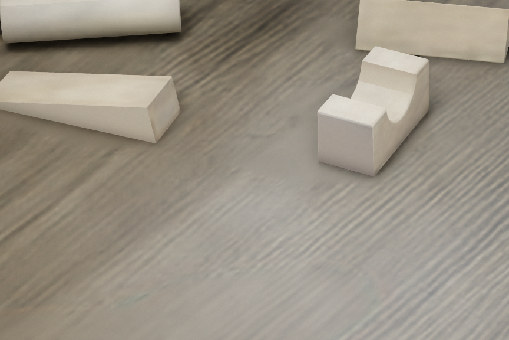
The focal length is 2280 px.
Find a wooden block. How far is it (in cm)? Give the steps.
Pixel: (357, 127)
Edges: (328, 164), (417, 56)
Span in the image = sqrt((417 - 328)**2 + (164 - 56)**2) = 140 px
Physical span ~ 6.9 cm
Depth = focal length * physical span / span in the image = 2280 * 6.9 / 140 = 112.4 cm
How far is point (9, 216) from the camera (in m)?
1.041
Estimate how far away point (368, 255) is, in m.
1.003
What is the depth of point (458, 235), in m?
1.012
